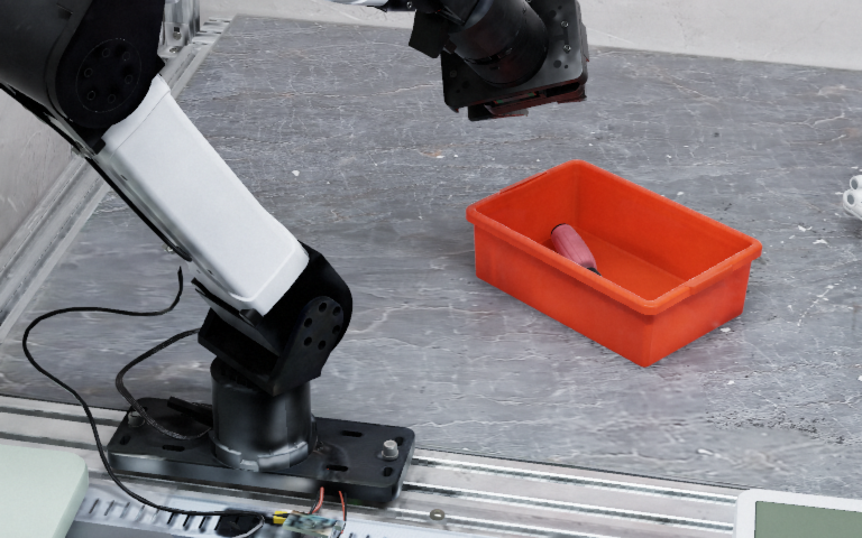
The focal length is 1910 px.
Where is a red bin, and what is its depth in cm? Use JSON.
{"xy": [627, 228], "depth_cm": 154.8}
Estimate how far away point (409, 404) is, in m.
1.375
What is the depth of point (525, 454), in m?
1.324
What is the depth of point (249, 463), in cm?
126.4
